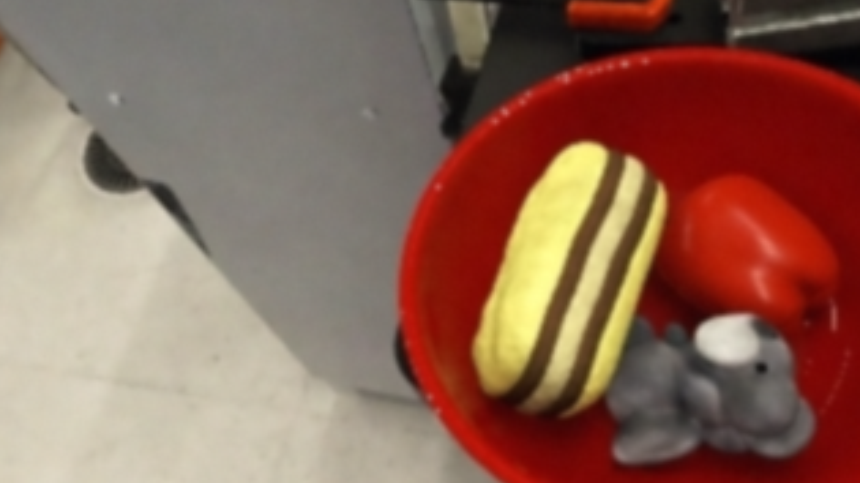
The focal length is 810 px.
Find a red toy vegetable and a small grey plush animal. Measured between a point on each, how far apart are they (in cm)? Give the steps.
Red toy vegetable: pixel (724, 252), depth ≈ 24.4 cm
Small grey plush animal: pixel (672, 399), depth ≈ 23.8 cm
Difference across the image ≈ 4.7 cm
Depth difference = 24.4 − 23.8 = 0.6 cm
Distance = √(difference across the image² + depth difference²) = √(4.7² + 0.6²) = 4.7 cm
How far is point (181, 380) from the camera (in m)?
1.15
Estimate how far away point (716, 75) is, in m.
0.26
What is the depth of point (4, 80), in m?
1.60
